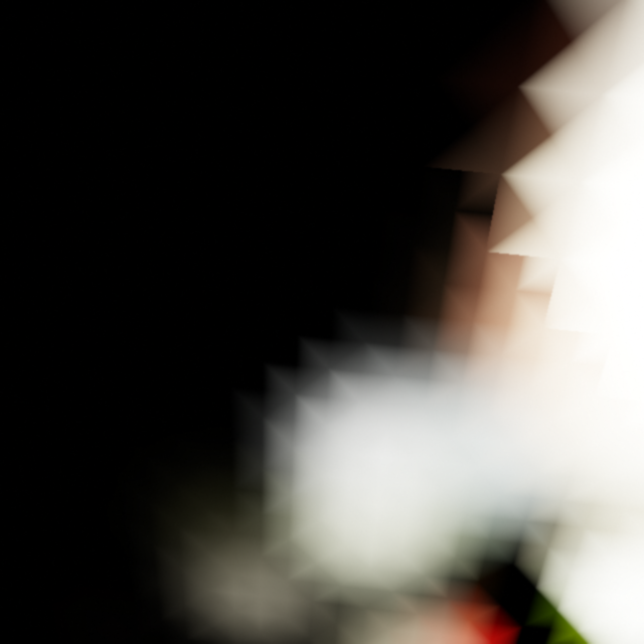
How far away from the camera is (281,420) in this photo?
311 mm

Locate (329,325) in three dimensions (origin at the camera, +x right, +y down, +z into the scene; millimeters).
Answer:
(5, 2, 284)

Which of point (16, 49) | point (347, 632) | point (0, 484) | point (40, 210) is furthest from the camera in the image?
point (347, 632)

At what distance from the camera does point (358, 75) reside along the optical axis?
0.234 meters

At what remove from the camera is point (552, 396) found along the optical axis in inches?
11.54

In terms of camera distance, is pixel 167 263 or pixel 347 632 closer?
pixel 167 263

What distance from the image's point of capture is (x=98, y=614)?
1.281 feet

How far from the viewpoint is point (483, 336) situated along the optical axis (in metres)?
0.281

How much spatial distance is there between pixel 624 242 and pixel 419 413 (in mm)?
151

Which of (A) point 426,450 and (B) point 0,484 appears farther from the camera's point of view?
(B) point 0,484

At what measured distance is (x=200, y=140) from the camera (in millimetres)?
249

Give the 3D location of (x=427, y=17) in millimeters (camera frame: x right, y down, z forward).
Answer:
(50, -144, 223)

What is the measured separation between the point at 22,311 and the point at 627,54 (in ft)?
1.171

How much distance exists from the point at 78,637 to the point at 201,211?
0.384m

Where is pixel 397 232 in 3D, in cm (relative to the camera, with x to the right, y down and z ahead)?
(4.2, -4.9, 26.1)

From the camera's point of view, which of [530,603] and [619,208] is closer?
[619,208]

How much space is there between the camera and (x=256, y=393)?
11.98 inches

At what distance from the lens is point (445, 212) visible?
256mm

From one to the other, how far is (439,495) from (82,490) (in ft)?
0.836

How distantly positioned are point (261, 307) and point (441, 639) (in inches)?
12.18

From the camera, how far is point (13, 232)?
0.898 ft

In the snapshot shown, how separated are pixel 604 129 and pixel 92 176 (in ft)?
0.881

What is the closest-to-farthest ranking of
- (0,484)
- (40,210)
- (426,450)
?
(40,210)
(426,450)
(0,484)
